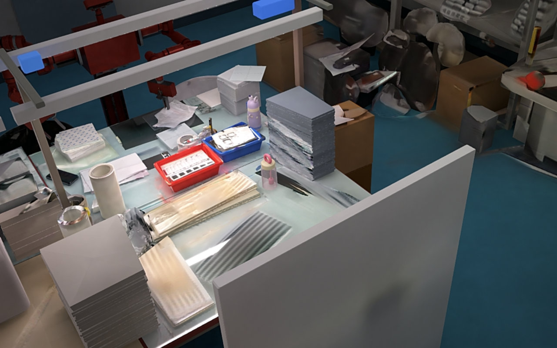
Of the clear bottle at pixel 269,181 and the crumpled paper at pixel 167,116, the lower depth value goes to the clear bottle.
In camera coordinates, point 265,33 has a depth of 2.41 metres.
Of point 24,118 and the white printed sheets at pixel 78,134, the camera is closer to point 24,118.
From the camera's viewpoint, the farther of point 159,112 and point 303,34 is point 303,34.
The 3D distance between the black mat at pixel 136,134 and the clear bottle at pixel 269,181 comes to 0.94 metres.
